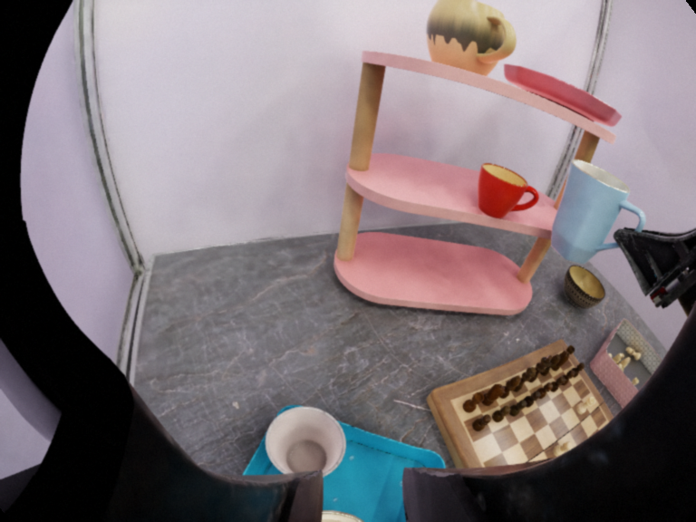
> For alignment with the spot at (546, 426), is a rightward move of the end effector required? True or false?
True
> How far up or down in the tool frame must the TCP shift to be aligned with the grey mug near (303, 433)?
Down: 5.3 inches
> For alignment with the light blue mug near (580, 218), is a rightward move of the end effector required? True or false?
True
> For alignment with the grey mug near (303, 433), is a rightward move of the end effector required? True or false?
False
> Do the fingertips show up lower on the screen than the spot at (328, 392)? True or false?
True
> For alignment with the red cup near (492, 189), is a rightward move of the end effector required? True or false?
True
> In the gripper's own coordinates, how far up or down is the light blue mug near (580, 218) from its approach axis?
Up: 3.9 inches
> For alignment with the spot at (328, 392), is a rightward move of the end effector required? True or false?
False
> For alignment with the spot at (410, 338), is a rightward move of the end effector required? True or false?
True
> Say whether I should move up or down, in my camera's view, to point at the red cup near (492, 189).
Up
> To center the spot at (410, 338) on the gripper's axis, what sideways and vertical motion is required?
Right: 3.6 inches and down: 3.0 inches
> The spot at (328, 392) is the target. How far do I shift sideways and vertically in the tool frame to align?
Left: 1.1 inches and down: 4.8 inches
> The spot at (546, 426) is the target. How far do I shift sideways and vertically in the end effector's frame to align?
Right: 10.5 inches and down: 6.9 inches
